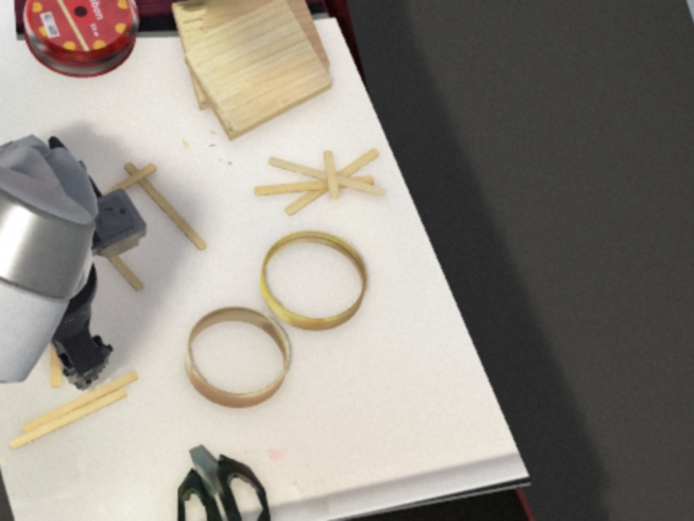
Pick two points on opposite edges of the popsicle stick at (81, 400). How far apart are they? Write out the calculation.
Actual size ≈ 11.2 cm
Opposite edges: (23, 429), (137, 374)
Size in the image = √((137 - 23)² + (429 - 374)²) = 127 px
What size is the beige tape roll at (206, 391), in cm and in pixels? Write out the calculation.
Actual size ≈ 9.2 cm
Opposite edges: (185, 357), (289, 357)
Size in the image = 289 - 185 = 104 px
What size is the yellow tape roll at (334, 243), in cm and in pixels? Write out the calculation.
Actual size ≈ 9.7 cm
Opposite edges: (260, 280), (367, 280)
Size in the image = 367 - 260 = 107 px
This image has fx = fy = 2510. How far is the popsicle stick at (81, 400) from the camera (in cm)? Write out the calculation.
Distance = focal length · actual size / size in the image = 2510 · 11.2 / 127 = 221.4 cm
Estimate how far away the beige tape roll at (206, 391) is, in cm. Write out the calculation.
Distance = focal length · actual size / size in the image = 2510 · 9.2 / 104 = 222.0 cm
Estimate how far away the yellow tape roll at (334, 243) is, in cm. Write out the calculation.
Distance = focal length · actual size / size in the image = 2510 · 9.7 / 107 = 227.5 cm
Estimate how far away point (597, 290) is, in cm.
312.9
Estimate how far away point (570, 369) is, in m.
3.065
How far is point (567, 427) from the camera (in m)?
3.023
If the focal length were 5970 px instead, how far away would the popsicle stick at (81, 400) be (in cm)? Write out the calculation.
Distance = focal length · actual size / size in the image = 5970 · 11.2 / 127 = 526.5 cm
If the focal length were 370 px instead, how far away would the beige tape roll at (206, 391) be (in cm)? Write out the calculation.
Distance = focal length · actual size / size in the image = 370 · 9.2 / 104 = 32.7 cm
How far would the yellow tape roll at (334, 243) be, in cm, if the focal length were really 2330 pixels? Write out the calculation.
Distance = focal length · actual size / size in the image = 2330 · 9.7 / 107 = 211.2 cm
